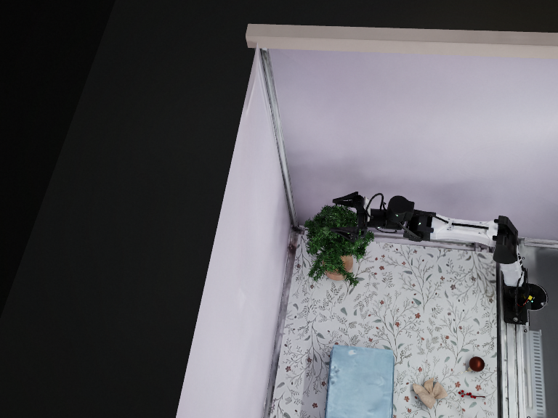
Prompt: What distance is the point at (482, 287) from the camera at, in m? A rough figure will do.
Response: 2.0

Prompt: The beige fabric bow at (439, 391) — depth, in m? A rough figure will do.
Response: 1.9

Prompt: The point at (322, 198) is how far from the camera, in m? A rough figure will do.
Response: 2.1

